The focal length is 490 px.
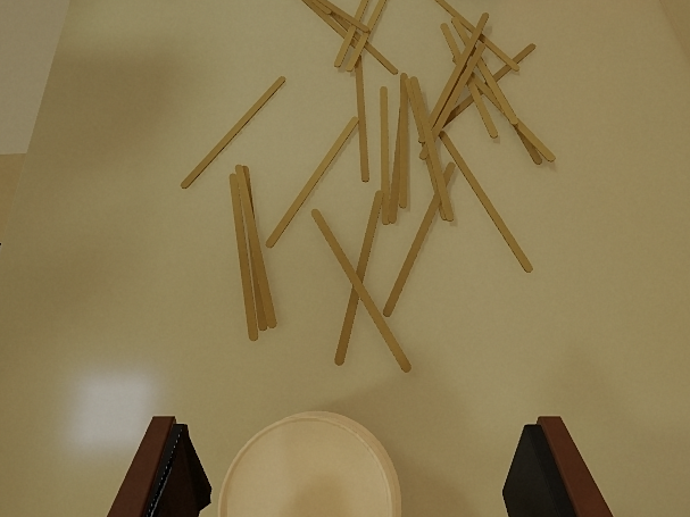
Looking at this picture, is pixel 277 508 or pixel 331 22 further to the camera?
pixel 331 22

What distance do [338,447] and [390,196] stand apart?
175mm

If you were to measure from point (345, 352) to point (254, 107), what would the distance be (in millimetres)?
176

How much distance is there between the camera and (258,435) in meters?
0.152

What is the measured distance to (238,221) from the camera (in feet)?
0.954

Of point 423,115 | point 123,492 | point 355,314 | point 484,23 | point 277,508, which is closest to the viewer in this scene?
point 123,492

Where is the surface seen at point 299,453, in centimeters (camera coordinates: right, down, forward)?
(-1.4, 6.0, 15.3)

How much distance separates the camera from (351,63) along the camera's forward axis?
34.0 cm

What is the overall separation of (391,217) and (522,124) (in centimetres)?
10.9

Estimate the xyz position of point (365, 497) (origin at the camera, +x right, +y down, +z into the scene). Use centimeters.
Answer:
(0.6, 7.0, 14.8)

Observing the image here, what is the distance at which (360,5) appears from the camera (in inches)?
14.46

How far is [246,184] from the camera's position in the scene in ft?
0.980

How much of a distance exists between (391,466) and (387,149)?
0.187 meters

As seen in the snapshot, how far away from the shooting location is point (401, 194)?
296 millimetres

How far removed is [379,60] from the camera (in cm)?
34.6

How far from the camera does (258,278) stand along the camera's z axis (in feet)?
0.897

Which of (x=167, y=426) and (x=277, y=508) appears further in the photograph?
(x=277, y=508)
